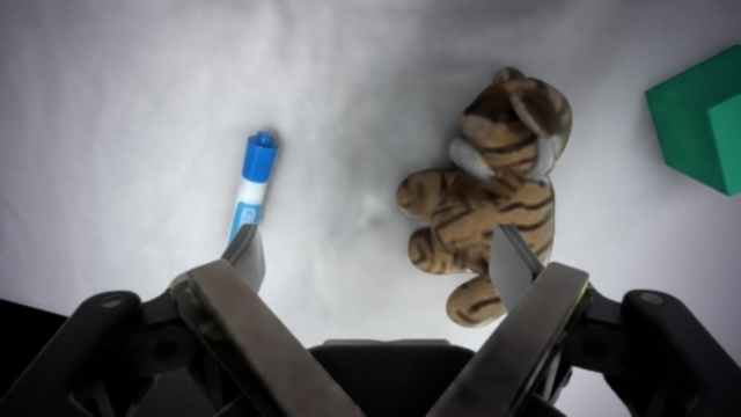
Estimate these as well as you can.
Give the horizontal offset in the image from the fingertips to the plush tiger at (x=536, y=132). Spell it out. right three inches
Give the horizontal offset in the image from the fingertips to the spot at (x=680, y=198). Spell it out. right eight inches
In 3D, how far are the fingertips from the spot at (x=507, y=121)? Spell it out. four inches
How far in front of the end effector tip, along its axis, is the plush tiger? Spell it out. two inches
